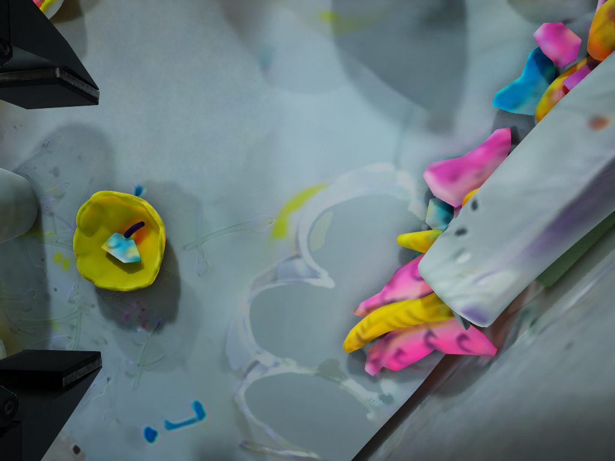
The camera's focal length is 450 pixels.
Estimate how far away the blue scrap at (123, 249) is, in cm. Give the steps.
Physical span: about 1.5 cm
Edges: (118, 258), (132, 237)
Span in pixels = sqrt((132 - 118)^2 + (258 - 237)^2) = 25 px
Distance = focal length * physical span / span in pixels = 450 * 1.5 / 25 = 27.0 cm
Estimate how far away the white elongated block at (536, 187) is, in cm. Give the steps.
Physical span: about 4.7 cm
Edges: (506, 157), (584, 235)
Span in pixels = sqrt((584 - 506)^2 + (235 - 157)^2) = 110 px
Distance = focal length * physical span / span in pixels = 450 * 4.7 / 110 = 19.2 cm
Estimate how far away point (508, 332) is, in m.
0.217
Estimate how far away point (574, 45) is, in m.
0.204
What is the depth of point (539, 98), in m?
0.215
